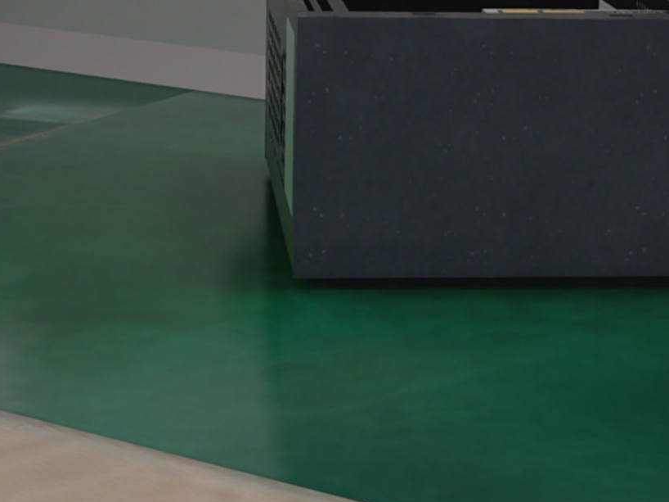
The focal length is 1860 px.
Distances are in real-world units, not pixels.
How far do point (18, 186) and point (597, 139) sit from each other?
0.489m

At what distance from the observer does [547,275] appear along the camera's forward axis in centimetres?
122.2

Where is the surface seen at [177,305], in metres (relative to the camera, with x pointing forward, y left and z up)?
(1.171, 0.099, -0.034)

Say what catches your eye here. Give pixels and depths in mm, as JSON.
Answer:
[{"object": "black computer case", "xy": [428, 165], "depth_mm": 1194}]

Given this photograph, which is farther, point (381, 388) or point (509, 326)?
point (509, 326)

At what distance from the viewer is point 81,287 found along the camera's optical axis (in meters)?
1.205

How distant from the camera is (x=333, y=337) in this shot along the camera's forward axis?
1117 millimetres

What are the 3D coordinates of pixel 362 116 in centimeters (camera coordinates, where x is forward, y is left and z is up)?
(118.1, -1.8, 8.5)

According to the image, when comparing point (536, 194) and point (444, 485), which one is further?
point (536, 194)

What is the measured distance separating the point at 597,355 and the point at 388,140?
200 millimetres

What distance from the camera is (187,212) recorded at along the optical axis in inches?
54.71

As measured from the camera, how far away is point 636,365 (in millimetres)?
1080

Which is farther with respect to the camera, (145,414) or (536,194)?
(536,194)

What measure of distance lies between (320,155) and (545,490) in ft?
1.153

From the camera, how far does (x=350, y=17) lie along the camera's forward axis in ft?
3.814

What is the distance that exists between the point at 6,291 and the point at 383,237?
0.245 m

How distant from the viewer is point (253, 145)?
1610 millimetres

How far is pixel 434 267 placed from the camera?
1.213 metres
